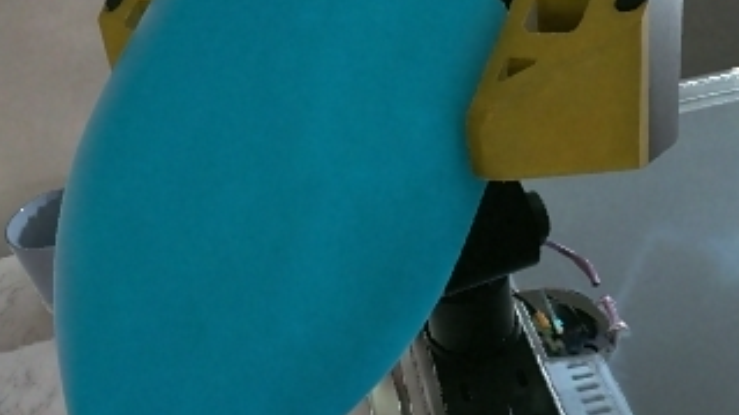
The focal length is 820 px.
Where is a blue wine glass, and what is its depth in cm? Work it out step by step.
Location: (265, 56)
Endpoints: (58, 218), (381, 380)
Size in pixels = √((381 - 58)² + (380 - 218)²) = 361 px
Actual size ≈ 6.3 cm
Distance from the camera = focal length · actual size / size in pixels = 820 · 6.3 / 361 = 14.3 cm
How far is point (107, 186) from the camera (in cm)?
13.4
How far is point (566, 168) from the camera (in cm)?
15.7
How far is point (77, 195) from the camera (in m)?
0.140
